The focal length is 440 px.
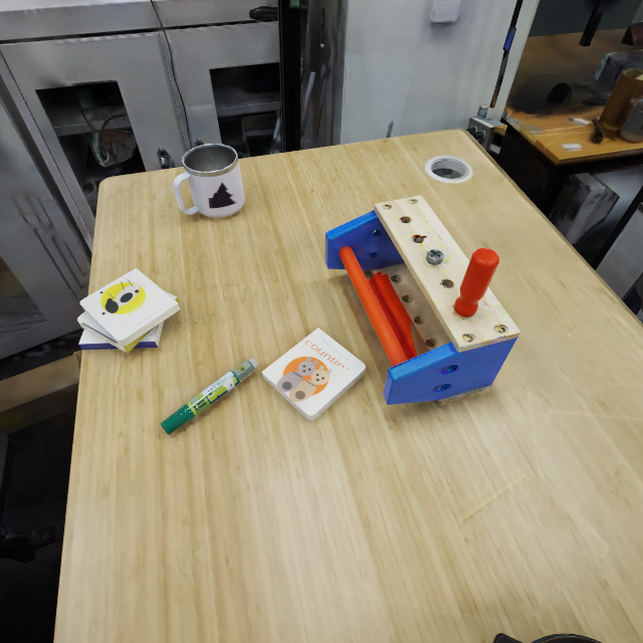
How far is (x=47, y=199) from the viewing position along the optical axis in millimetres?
1348

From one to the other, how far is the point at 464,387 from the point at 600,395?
175 millimetres

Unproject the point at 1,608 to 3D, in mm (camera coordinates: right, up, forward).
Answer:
(-835, -749, 1160)

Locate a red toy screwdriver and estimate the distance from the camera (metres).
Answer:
[483,261], 0.411 metres

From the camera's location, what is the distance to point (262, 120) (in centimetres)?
154.9

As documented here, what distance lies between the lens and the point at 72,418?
1.51m

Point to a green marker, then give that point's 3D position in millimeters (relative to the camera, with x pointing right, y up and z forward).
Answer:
(220, 388), at (-121, -80, 533)

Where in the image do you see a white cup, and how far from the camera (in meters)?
(213, 182), 0.705 meters

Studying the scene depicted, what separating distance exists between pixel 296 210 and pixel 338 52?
697 millimetres

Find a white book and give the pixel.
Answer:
(311,361)

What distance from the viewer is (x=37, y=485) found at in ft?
4.47

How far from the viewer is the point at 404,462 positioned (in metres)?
0.49

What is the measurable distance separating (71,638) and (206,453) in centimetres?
19.3

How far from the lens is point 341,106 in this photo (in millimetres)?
1278

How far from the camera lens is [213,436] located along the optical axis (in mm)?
514

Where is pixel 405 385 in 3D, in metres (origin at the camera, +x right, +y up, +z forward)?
(0.090, -0.068, 0.476)

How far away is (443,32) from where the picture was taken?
3.901ft

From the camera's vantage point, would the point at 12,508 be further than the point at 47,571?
Yes

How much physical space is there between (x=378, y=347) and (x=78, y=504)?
0.39 m

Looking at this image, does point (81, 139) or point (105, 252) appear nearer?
point (105, 252)

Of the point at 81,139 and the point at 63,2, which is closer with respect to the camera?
the point at 63,2
